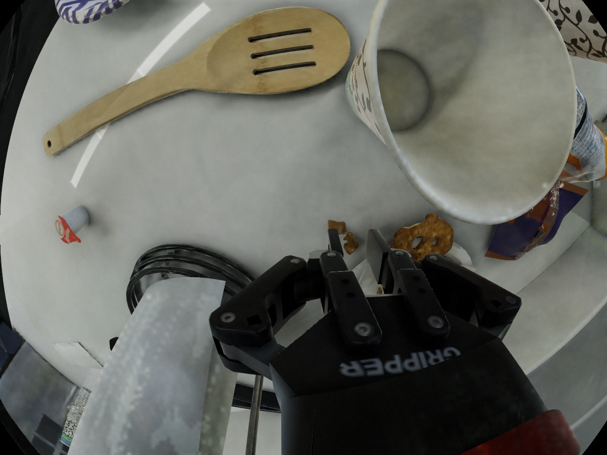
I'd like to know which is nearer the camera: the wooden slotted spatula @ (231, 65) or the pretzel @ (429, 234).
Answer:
The wooden slotted spatula.
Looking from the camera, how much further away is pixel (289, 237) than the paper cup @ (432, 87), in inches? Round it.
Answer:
3 in.
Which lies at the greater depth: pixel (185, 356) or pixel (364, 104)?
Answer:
Pixel (185, 356).
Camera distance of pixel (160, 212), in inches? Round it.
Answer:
7 in.
